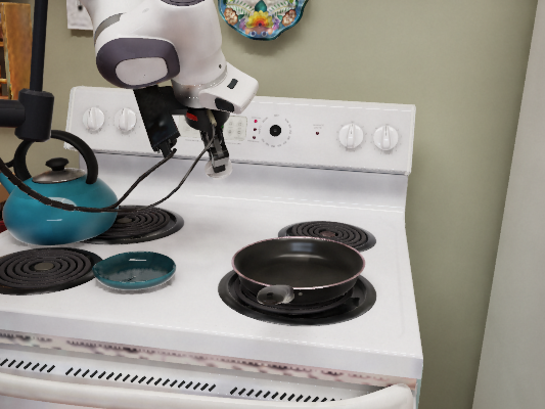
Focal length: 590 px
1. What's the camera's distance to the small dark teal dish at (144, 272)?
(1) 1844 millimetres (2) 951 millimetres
2
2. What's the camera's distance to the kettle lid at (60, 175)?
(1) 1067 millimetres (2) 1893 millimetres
1
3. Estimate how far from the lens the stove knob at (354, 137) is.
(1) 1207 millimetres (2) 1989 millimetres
1
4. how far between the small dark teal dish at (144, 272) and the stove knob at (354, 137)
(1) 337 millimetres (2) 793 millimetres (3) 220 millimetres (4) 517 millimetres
4
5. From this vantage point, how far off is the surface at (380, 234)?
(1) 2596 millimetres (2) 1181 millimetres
2
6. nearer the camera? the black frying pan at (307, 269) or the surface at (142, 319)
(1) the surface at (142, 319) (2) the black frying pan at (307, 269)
1
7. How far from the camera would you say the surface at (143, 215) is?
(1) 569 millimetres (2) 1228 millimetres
2
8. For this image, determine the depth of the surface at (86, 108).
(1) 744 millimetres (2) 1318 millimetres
2
